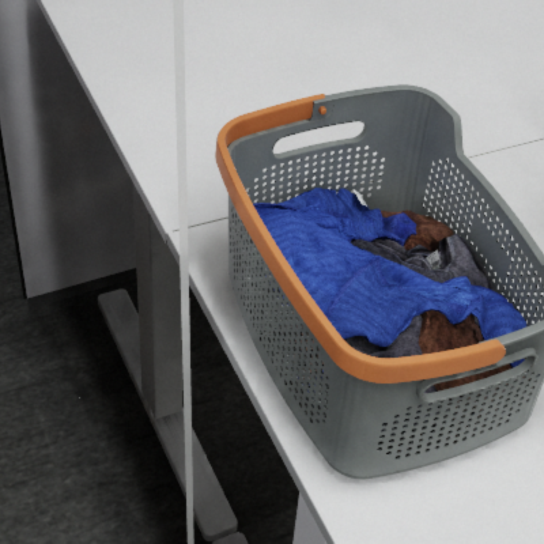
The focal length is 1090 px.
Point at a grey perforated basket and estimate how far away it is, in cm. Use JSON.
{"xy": [351, 410], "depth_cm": 97.6}
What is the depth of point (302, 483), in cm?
105.4
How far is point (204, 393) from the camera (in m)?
2.051
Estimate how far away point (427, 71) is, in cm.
156.7
